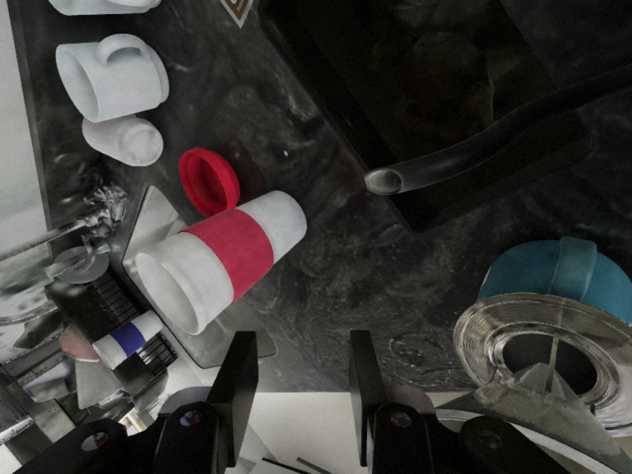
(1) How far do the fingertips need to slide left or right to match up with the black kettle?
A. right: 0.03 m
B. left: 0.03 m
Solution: A.
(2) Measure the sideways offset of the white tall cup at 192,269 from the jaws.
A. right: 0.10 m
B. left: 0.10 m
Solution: B.
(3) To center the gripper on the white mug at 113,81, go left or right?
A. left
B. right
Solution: A.
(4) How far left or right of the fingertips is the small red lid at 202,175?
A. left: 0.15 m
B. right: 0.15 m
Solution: A.
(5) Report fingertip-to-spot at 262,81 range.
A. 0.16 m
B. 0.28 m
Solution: B.
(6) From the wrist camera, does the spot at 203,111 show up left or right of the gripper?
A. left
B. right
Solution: A.
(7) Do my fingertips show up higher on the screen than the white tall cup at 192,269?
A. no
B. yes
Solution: A.
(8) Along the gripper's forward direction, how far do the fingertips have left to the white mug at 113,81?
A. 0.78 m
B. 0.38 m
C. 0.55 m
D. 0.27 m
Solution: D.
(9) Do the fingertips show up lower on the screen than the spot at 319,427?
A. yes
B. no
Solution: B.
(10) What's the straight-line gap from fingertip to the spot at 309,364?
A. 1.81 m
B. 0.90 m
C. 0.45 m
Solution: C.
